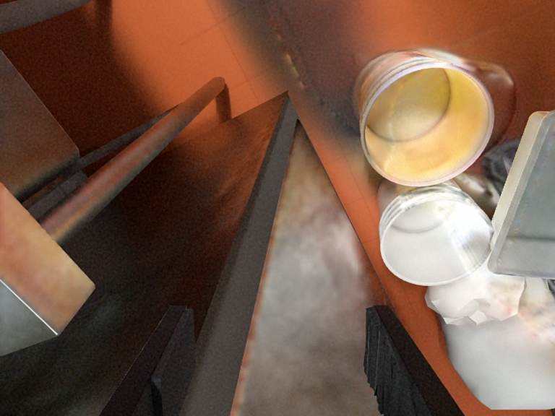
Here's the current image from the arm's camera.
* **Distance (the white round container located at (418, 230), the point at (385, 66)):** 51.4 cm
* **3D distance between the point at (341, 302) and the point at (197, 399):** 43.2 cm
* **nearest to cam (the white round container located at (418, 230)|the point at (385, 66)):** The point at (385, 66)
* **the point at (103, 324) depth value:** 35.6 cm
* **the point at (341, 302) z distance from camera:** 65.3 cm
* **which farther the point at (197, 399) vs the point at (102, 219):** The point at (102, 219)
